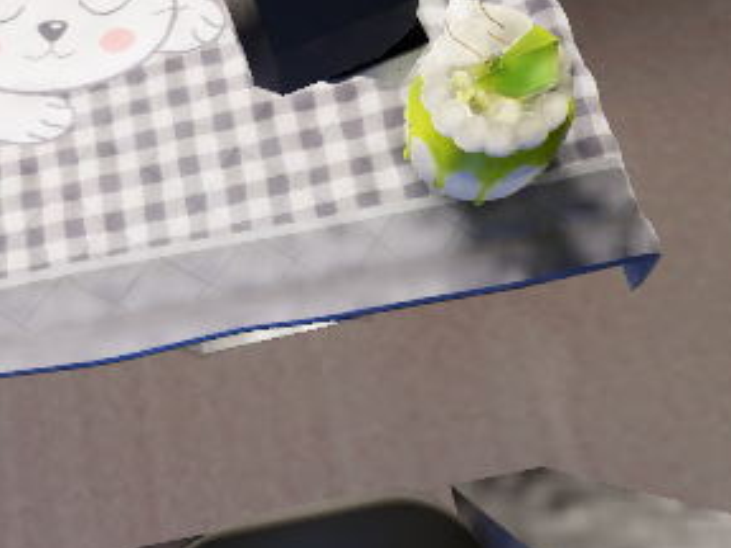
How much further from the camera does the spot at (6,364) appear to be than the spot at (321,8) in m? Format: JSON
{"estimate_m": 0.146}
the depth at the spot at (326,260) in m? Format: JSON
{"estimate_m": 0.286}
the camera and the spot at (85,112) more than 0.47 metres apart? Format: JSON
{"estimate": false}
How far is the spot at (321,8) away from the spot at (257,267) in m? Format: JSON
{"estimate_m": 0.170}
Work out how far the spot at (364,308) is from the spot at (85,112). Measure in m. Format: JSON
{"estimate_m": 0.177}
depth from camera for the spot at (364,308)
Measure in m. Format: JSON
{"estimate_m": 0.279}
